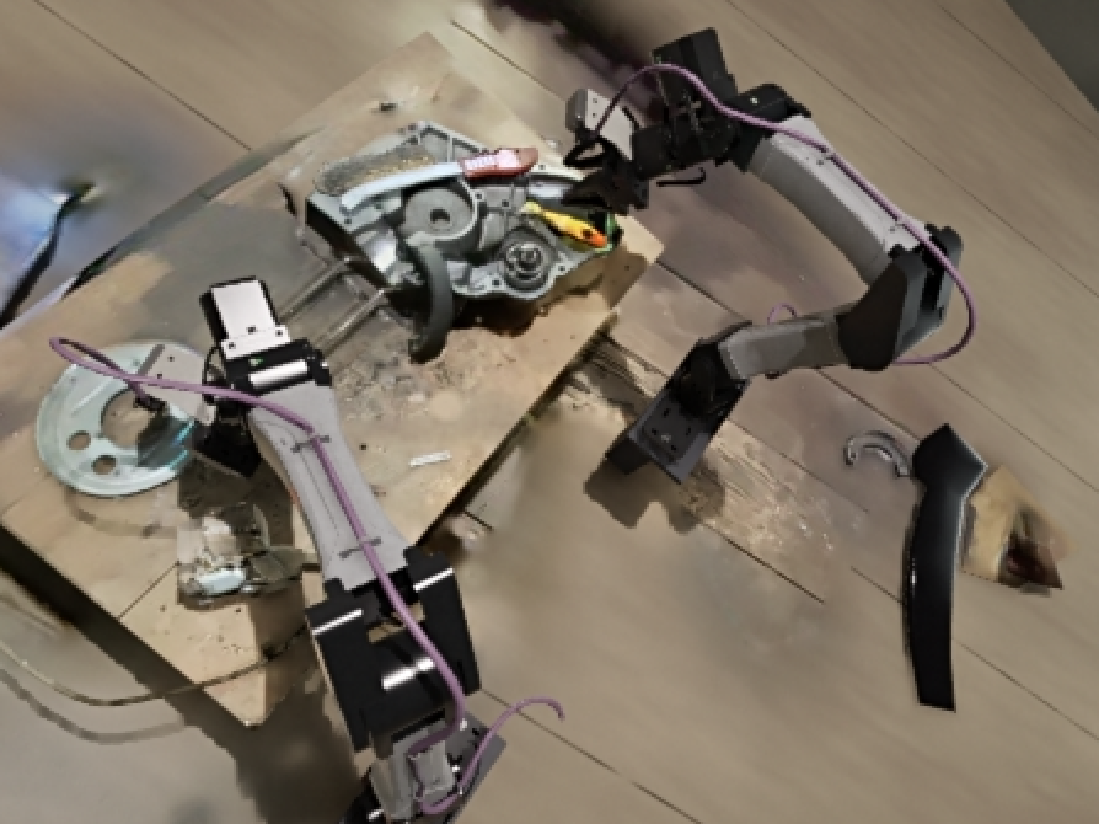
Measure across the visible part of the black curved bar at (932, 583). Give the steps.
True size ≈ 56.4 cm
Endpoints: (917, 700), (953, 428)
Size in pixels = √((953 - 917)² + (700 - 428)²) = 274 px
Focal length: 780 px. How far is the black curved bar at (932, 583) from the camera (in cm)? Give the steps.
Distance from the camera = focal length × true size / size in pixels = 780 × 56.4 / 274 = 160.6 cm
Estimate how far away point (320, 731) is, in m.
1.074
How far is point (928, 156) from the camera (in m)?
1.929
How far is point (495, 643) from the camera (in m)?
1.195
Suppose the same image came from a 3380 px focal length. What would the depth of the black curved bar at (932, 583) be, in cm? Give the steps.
Distance from the camera = focal length × true size / size in pixels = 3380 × 56.4 / 274 = 695.7 cm
